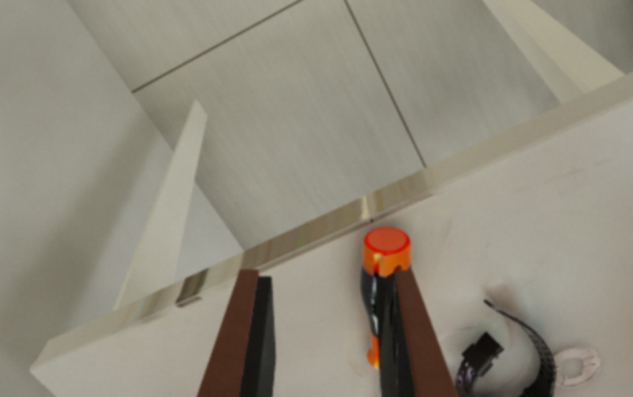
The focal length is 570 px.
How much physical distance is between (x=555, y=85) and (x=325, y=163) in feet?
2.07

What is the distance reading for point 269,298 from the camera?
12.0 cm

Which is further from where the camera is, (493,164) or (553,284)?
(553,284)

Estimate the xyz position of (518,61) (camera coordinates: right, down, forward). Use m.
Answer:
(0.372, -0.253, 1.044)

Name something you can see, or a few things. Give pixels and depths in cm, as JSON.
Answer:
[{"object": "translucent plastic ring", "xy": [593, 365], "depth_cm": 42.0}, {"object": "black sport watch", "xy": [480, 362], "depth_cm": 38.9}]

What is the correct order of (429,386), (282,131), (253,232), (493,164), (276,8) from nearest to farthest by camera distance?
(429,386) < (493,164) < (276,8) < (282,131) < (253,232)

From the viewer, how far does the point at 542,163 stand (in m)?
0.34

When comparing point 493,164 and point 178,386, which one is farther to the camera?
point 178,386

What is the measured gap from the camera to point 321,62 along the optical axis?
1047 mm

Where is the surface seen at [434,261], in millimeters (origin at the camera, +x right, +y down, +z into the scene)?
(79, 42, 378)

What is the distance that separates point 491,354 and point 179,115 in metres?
0.85

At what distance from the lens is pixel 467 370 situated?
1.309ft

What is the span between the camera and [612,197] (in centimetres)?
35.3

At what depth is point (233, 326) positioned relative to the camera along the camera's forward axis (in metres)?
0.11

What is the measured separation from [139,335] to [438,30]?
805 millimetres

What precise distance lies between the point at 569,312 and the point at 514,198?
0.11 m

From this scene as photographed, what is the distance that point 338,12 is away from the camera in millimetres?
1003

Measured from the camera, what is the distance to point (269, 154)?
1.14 meters
